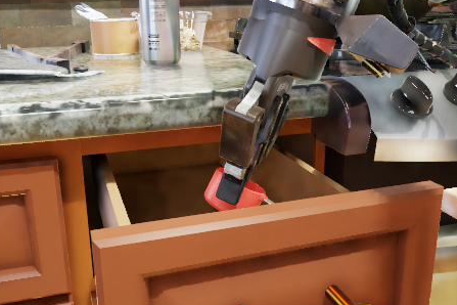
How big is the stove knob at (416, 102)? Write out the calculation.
Actual span ≈ 4.6 cm
Opposite edges: (399, 86), (429, 115)
Span in pixels = √((429 - 399)² + (115 - 86)²) = 42 px
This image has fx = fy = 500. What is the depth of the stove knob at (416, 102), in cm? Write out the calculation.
Distance from the camera = focal length · actual span / span in pixels = 500 · 4.6 / 42 = 54.8 cm
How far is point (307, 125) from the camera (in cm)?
58.5
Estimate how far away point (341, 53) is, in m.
0.64
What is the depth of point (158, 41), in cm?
68.8
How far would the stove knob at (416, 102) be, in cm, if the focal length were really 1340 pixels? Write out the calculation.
Distance from the camera = focal length · actual span / span in pixels = 1340 · 4.6 / 42 = 146.8 cm
